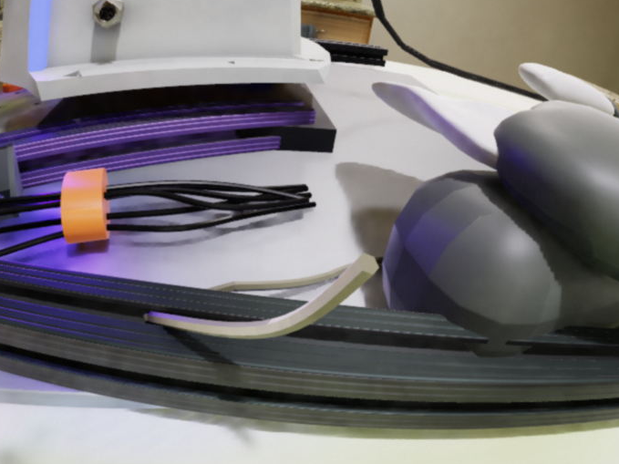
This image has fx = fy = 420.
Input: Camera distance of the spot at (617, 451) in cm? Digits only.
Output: 10.8
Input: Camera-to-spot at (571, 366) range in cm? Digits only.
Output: 10.0
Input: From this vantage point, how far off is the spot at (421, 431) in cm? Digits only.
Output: 11.4
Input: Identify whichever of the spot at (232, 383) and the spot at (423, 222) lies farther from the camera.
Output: spot at (423, 222)
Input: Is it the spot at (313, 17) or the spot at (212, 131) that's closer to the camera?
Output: spot at (212, 131)
